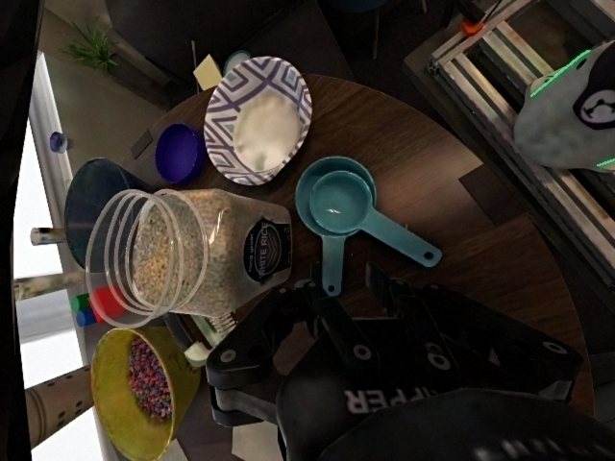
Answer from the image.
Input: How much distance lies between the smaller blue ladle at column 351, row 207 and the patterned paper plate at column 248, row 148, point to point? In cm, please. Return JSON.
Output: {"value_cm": 17.0}
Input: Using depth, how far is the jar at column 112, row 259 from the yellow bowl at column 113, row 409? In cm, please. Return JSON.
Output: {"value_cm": 32.0}
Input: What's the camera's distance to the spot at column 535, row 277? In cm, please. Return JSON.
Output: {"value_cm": 17.0}
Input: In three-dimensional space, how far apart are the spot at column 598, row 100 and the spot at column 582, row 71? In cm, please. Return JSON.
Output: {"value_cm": 5.5}
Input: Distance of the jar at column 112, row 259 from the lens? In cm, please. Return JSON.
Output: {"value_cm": 14.6}
